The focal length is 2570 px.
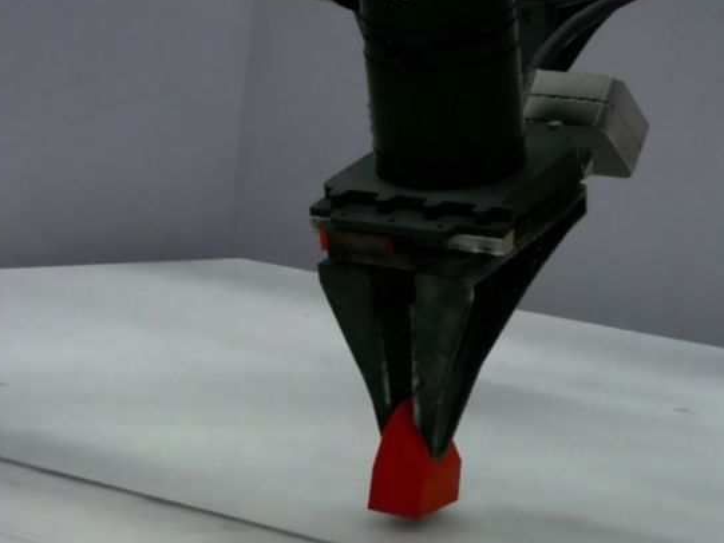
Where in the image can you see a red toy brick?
(394, 470)

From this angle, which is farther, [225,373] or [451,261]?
[225,373]

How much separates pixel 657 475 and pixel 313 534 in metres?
0.242

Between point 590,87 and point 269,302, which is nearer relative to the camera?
point 590,87

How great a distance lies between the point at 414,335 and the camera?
93.0 cm

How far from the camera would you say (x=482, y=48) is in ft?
2.998

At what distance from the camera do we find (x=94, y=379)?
3.947ft

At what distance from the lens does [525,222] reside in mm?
942

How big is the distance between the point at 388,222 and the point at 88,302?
574mm

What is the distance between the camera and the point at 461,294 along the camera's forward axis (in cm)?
91.2

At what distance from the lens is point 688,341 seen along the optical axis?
1589mm

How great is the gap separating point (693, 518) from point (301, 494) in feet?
0.526

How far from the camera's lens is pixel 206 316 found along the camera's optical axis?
1465 millimetres

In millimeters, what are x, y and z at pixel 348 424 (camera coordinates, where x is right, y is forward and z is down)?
(-6, 1154, 69)

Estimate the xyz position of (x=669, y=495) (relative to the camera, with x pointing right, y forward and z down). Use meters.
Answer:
(0.128, 1.066, 0.093)

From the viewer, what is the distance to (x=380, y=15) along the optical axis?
91.4cm

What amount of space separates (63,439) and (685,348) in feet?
1.974
